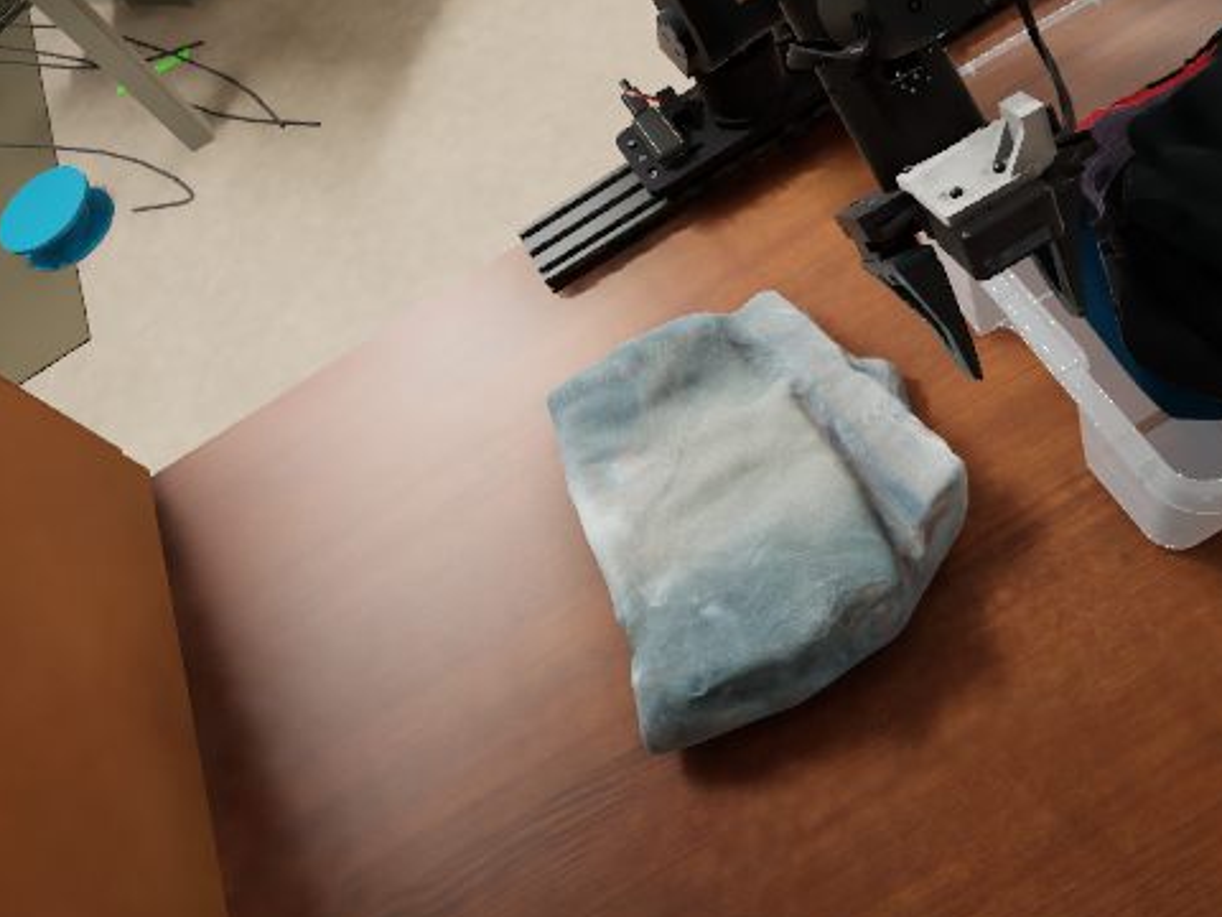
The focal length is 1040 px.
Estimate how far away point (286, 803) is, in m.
0.660
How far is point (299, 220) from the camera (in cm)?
204.9
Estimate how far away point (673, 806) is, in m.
0.585
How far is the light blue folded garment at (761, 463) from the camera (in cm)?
64.1
